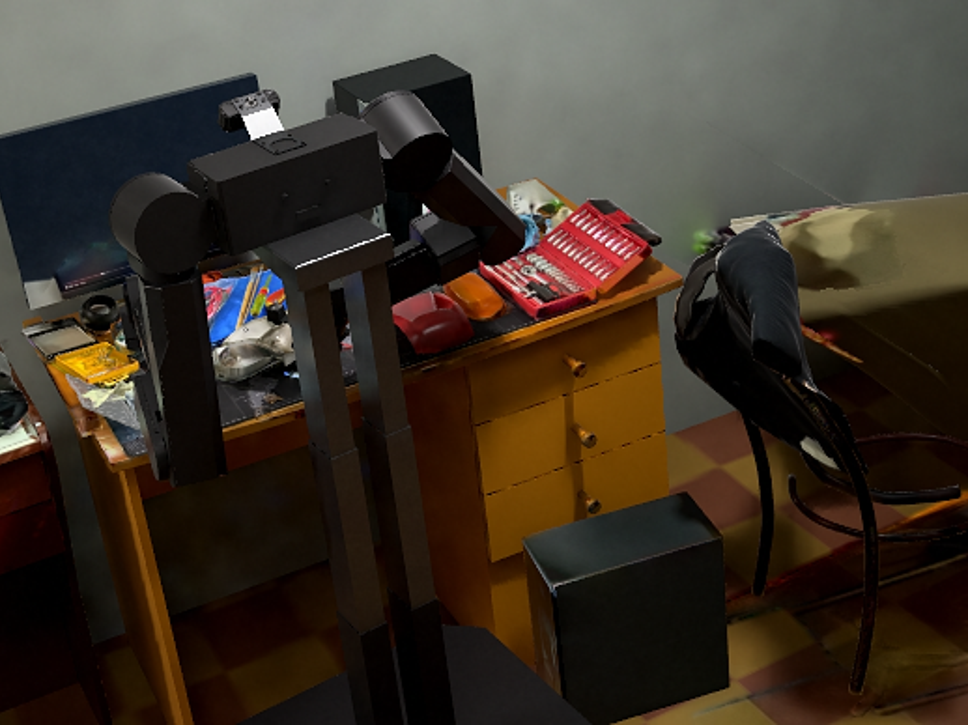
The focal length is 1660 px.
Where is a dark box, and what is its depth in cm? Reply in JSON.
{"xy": [589, 578], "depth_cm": 305.6}
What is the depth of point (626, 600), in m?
3.104
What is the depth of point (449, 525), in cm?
340.5
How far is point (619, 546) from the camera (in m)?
3.121
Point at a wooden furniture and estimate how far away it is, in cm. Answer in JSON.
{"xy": [625, 404], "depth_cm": 322.7}
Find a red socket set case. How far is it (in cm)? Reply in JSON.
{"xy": [535, 309], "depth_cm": 303.7}
